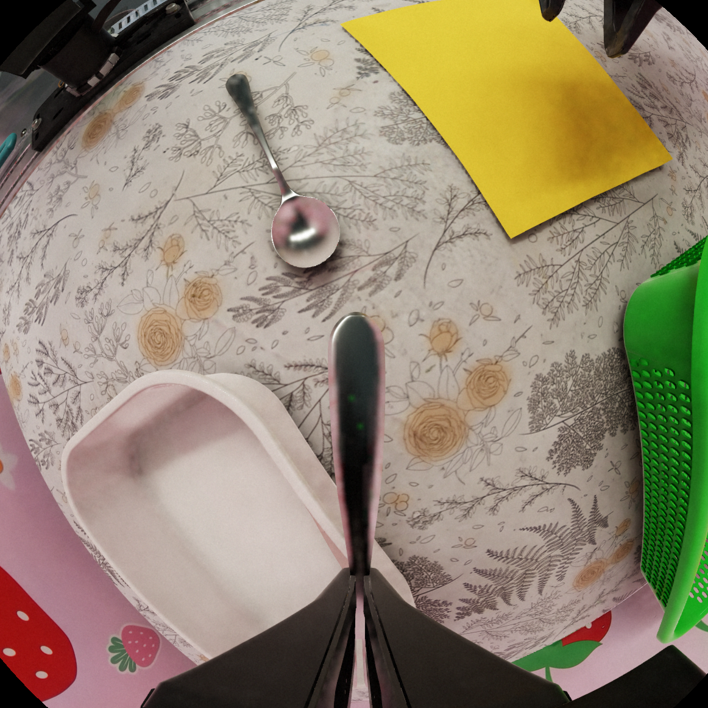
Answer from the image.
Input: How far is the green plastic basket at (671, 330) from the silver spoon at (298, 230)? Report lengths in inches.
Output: Roughly 8.3in
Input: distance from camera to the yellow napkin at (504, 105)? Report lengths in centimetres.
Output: Roughly 15.1cm
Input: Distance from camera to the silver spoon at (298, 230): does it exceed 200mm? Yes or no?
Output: No
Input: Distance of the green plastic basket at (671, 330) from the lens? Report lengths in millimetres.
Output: Roughly 108mm
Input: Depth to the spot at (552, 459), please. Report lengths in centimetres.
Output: Roughly 18.0cm
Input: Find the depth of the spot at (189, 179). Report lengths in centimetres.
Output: Roughly 16.8cm
